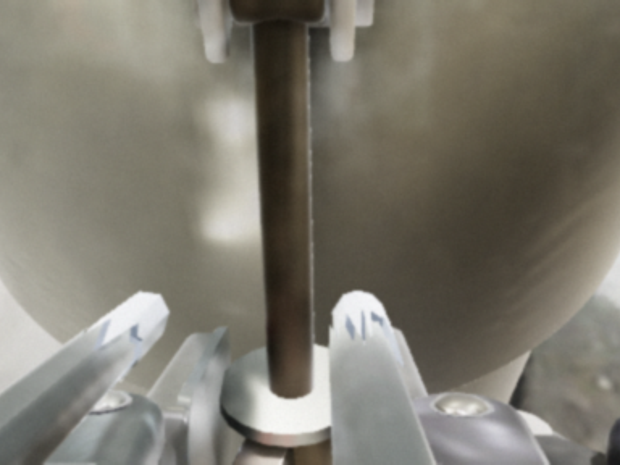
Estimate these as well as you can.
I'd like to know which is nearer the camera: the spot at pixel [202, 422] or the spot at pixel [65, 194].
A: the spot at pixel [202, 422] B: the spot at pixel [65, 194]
A
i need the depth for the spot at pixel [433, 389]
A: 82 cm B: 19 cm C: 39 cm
B
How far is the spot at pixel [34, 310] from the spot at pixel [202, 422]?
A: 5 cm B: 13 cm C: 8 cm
B
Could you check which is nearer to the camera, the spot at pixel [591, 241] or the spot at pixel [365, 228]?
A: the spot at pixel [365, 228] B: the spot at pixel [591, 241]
A
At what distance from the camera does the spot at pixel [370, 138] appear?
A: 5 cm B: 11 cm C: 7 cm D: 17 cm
B
